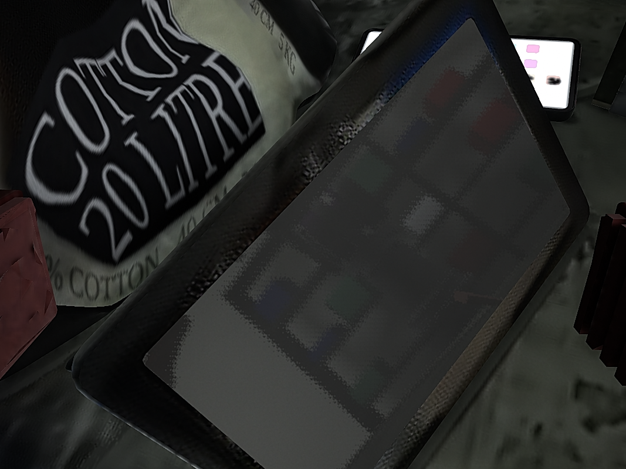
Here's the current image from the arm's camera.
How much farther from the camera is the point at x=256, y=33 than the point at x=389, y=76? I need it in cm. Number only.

12.3

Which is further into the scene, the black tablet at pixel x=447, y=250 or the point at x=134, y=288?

point at x=134, y=288

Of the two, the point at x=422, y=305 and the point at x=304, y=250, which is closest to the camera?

point at x=304, y=250

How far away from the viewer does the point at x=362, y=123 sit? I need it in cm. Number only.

21.4

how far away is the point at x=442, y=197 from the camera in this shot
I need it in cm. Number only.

23.9

